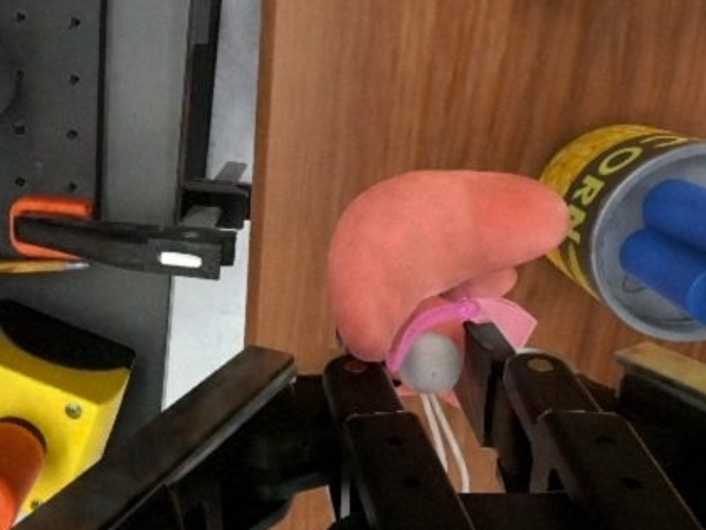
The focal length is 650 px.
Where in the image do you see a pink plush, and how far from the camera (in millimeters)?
(427,226), 135 millimeters

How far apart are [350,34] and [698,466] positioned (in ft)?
0.612

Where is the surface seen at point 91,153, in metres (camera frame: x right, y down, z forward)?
(-0.124, -0.053, 0.292)

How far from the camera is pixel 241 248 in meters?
1.053

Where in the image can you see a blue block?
[688,221]

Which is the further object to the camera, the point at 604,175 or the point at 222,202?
the point at 222,202

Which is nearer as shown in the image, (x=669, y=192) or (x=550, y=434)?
(x=550, y=434)

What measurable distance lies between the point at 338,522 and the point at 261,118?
0.193 m

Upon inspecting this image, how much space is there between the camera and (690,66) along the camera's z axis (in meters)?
0.270

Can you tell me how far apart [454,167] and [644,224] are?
7.2 centimetres

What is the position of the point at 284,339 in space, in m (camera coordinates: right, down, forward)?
(-0.031, 0.033, 0.292)

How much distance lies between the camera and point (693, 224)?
0.204m

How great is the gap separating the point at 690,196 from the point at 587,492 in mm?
145

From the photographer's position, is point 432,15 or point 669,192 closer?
point 669,192

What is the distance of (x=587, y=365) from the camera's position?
0.308m

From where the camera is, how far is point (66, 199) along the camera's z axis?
0.962ft

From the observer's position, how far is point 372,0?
0.821 ft

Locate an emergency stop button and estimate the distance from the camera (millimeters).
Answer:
(19, 421), 280 millimeters

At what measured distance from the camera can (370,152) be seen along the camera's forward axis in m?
0.269

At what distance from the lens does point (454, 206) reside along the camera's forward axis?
0.446ft
